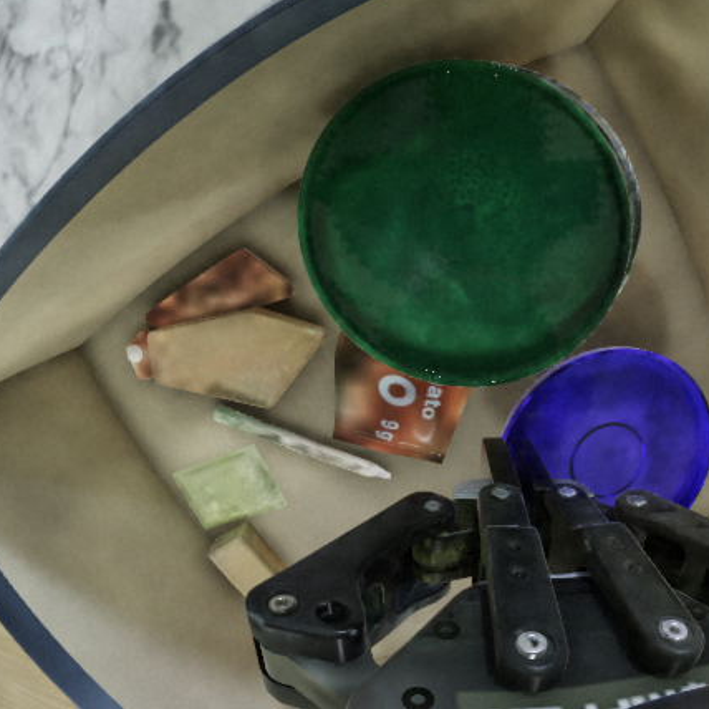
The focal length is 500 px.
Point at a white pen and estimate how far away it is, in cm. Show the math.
Pixel: (260, 431)
Edges: (215, 411), (390, 477)
Size in pixels = sqrt((390 - 215)^2 + (477 - 411)^2) = 187 px
Physical size: about 8.1 cm
Distance = focal length * physical size / size in pixels = 500 * 8.1 / 187 = 21.7 cm
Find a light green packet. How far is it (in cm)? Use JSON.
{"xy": [212, 501], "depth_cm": 22.3}
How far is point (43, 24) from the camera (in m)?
0.149
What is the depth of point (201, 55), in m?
0.064
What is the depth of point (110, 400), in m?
0.212
